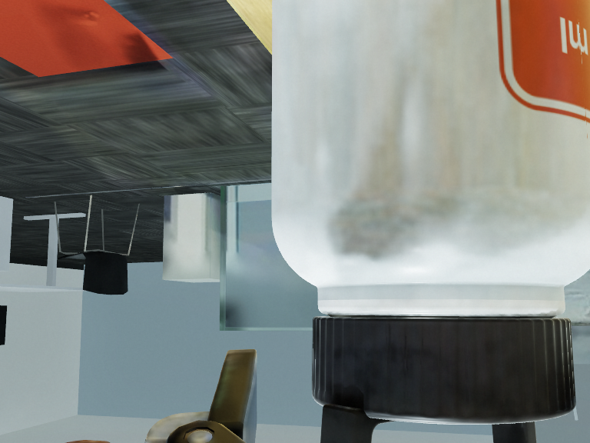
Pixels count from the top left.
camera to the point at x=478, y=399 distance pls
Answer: Approx. 13.3 centimetres.
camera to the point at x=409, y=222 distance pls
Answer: Approx. 12.8 centimetres.
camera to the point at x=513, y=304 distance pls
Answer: Approx. 13.6 centimetres.
